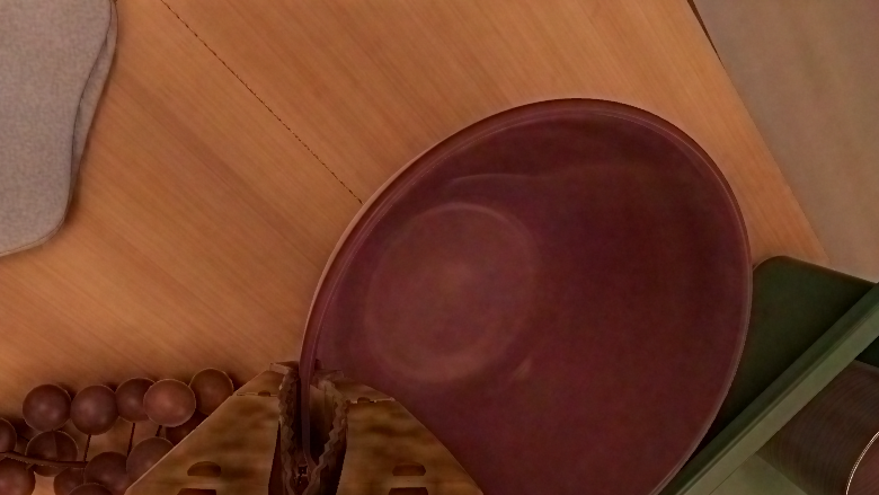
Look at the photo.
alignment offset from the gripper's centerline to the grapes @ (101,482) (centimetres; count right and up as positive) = -7, -4
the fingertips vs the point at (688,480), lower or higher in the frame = higher
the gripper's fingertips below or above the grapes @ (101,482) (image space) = above
